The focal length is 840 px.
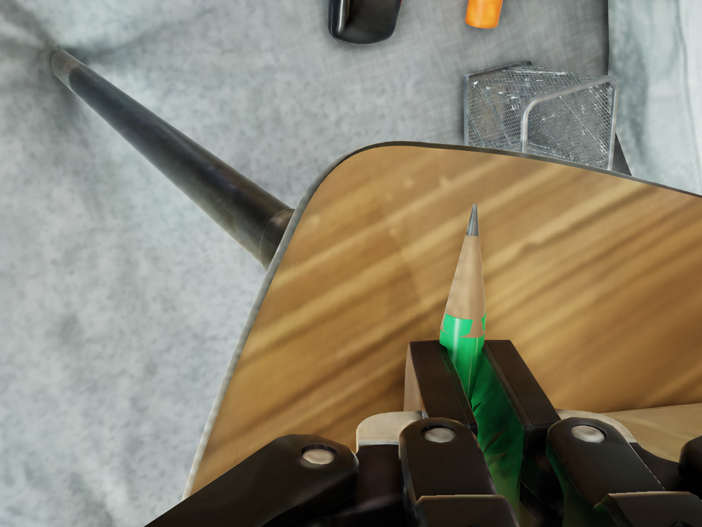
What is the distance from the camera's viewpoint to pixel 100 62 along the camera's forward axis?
610mm

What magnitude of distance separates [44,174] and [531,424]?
0.536m

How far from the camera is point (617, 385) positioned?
0.208m

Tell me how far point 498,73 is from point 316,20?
0.189 metres

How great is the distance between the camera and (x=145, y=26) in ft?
1.968

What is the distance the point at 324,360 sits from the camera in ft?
0.551

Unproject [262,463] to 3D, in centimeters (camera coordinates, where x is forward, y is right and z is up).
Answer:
(11.4, -1.2, -2.7)

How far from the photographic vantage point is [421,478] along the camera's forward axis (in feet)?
0.361

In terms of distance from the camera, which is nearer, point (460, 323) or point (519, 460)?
point (519, 460)

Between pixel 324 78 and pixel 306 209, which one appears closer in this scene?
pixel 306 209

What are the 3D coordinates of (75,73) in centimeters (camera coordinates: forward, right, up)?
(56.1, -18.4, 12.7)

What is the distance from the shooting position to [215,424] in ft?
0.526

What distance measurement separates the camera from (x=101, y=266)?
0.635m

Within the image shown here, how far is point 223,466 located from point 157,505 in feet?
1.916

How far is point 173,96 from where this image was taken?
0.614 m

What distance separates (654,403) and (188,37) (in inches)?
19.26

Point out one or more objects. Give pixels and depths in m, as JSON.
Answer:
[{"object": "grey mesh pen holder", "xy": [498, 100], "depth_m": 0.760}, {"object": "green pencil", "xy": [463, 300], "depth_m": 0.158}]

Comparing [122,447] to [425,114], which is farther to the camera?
[425,114]
